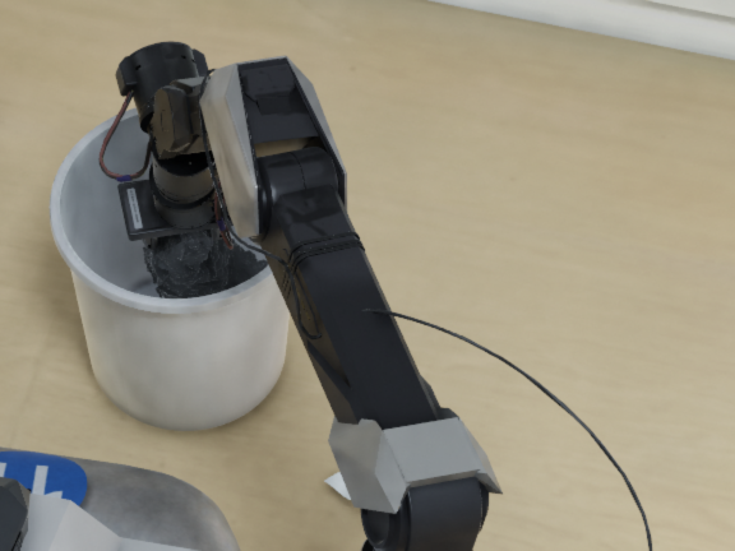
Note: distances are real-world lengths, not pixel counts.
The distance from the spot at (x=334, y=410) to the spot at (x=461, y=88) is 0.93 metres.
The spot at (x=522, y=287) and the spot at (x=64, y=68) sit about 0.53 metres from each other.
The spot at (x=334, y=410) lies at roughly 2.14 metres from the camera.
Comparing the spot at (x=599, y=149) with the spot at (x=394, y=514), the nearer to the camera is the spot at (x=394, y=514).
The z-distance from the camera to the spot at (x=461, y=88) is 3.02 metres.
